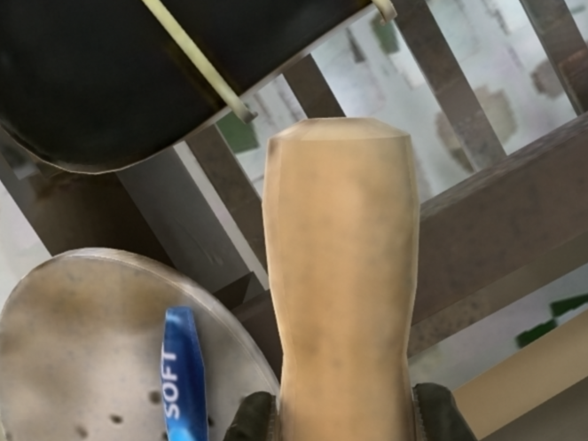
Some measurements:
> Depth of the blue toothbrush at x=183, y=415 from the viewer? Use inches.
6.6 inches
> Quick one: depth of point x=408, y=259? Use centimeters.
8.8 centimeters
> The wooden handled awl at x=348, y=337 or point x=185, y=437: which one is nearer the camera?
The wooden handled awl at x=348, y=337
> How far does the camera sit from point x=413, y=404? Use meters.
0.096 meters
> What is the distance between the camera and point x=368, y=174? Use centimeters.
8.2 centimeters
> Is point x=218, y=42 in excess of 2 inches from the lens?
Yep
